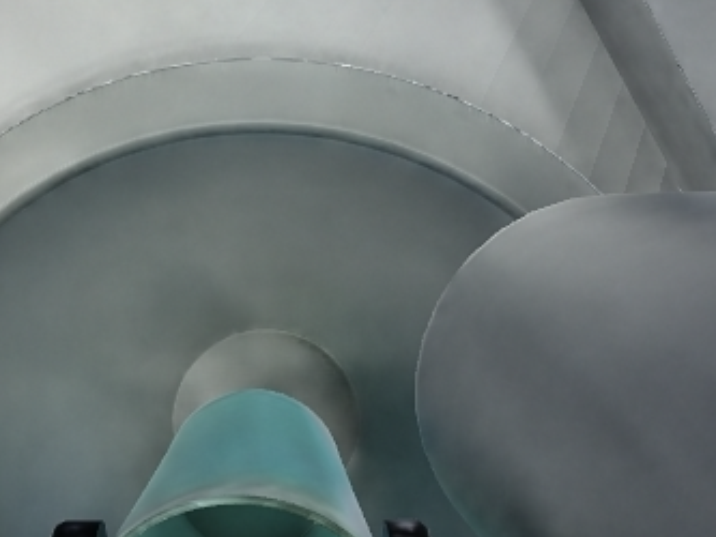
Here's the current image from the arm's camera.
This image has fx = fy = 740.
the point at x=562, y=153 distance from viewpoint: 13.0 cm
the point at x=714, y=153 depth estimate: 11.9 cm
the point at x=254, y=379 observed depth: 19.1 cm
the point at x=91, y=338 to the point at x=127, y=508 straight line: 4.7 cm
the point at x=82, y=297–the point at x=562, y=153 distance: 10.5 cm
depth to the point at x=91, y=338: 17.1 cm
